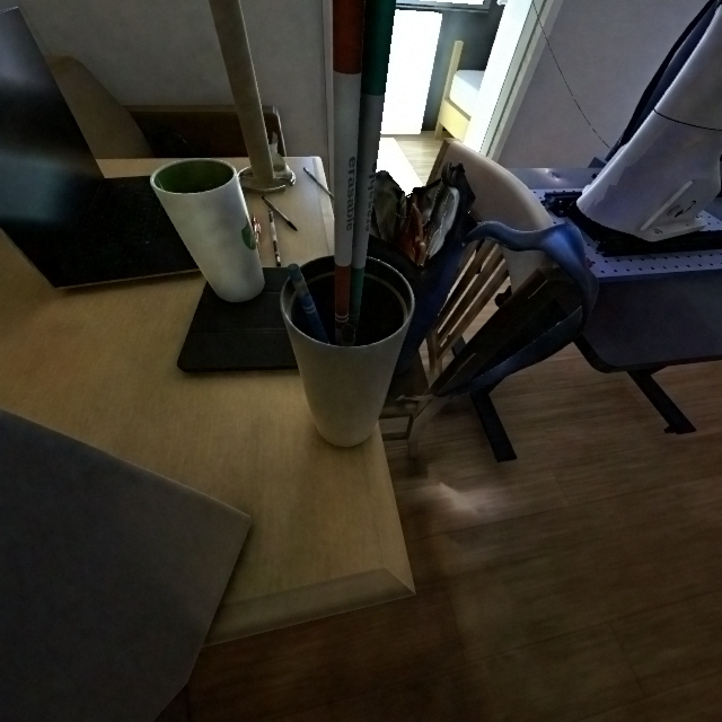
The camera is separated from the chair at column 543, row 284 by 328 millimeters.
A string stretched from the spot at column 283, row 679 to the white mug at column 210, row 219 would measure 1097 millimeters.
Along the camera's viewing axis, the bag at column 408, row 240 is 567 millimeters out.
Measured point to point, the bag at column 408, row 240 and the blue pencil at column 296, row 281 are 481 millimeters apart.
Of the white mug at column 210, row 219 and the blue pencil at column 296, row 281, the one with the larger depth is the white mug.
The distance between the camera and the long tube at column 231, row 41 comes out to 428 millimeters.
